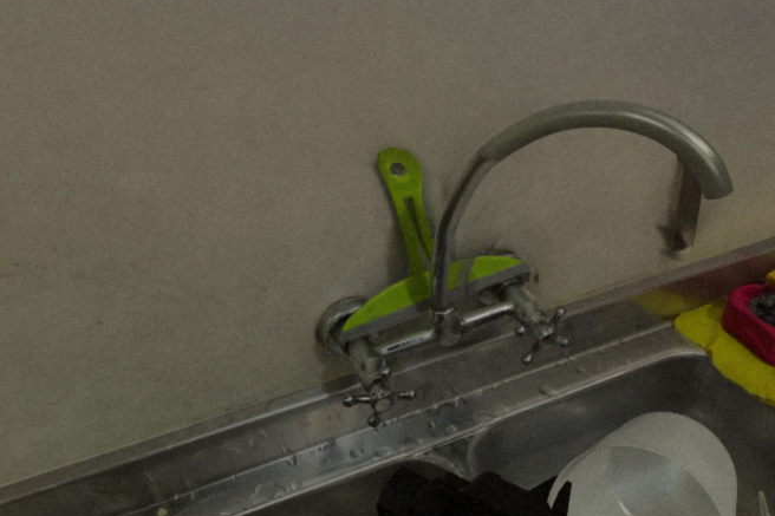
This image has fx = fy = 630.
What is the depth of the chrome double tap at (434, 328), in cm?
59.3
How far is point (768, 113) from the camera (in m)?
0.69
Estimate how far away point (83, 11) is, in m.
0.41
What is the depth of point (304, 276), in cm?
56.8
